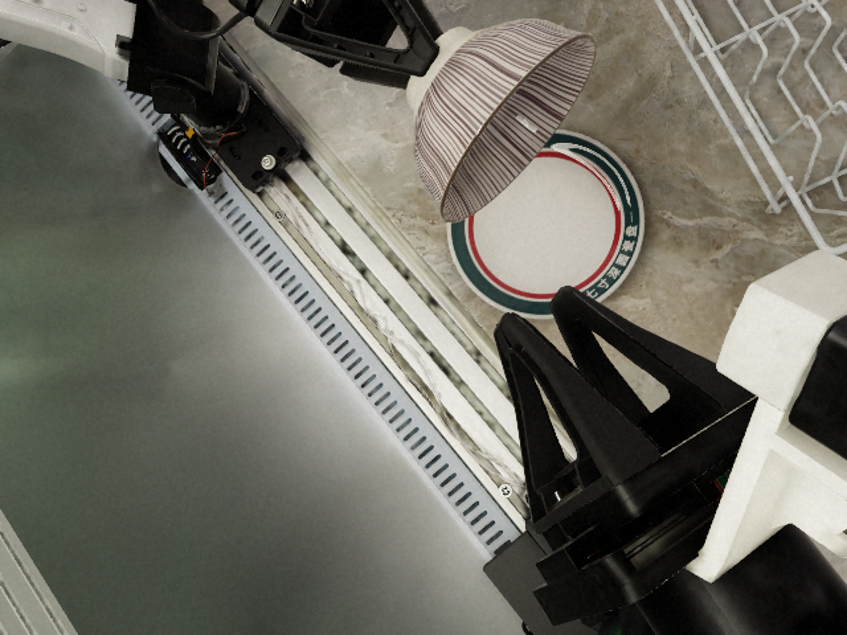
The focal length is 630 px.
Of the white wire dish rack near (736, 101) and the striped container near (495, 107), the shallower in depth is the striped container.
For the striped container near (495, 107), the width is 3.6 in.
